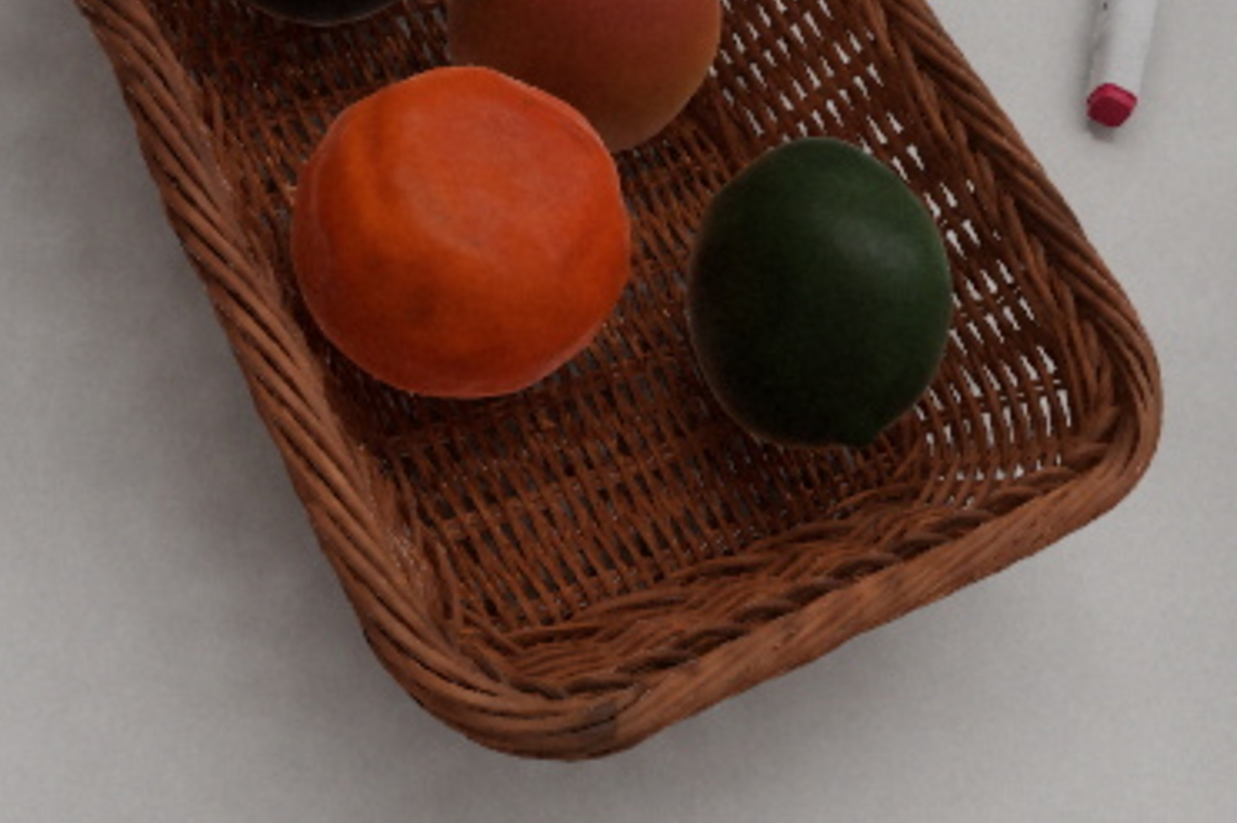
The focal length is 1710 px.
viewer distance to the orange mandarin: 357mm
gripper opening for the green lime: 62mm
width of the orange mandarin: 73mm
